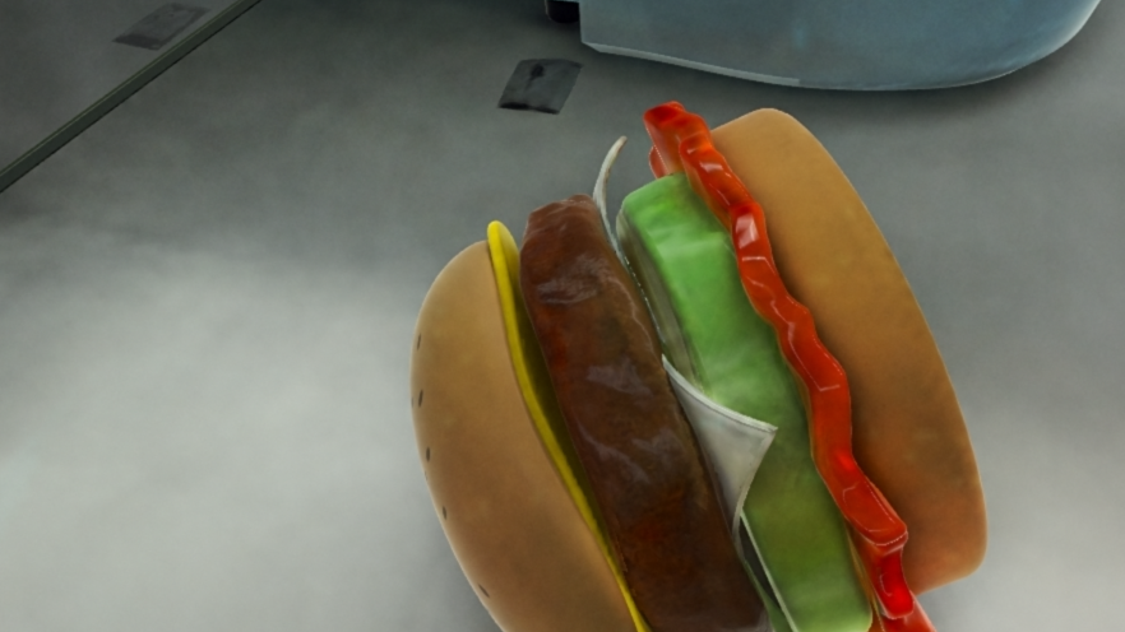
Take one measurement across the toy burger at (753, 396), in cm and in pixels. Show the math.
Actual size ≈ 5.9 cm
Endpoints: (440, 522), (928, 327)
Size in the image = sqrt((928 - 440)^2 + (522 - 327)^2) = 526 px
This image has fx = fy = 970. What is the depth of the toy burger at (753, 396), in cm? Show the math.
Distance from the camera = focal length * actual size / size in the image = 970 * 5.9 / 526 = 10.9 cm
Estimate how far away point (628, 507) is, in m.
0.105
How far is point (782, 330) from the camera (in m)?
0.100
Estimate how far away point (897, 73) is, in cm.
23.8
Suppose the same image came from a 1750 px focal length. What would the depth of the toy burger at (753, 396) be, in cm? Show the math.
Distance from the camera = focal length * actual size / size in the image = 1750 * 5.9 / 526 = 19.6 cm
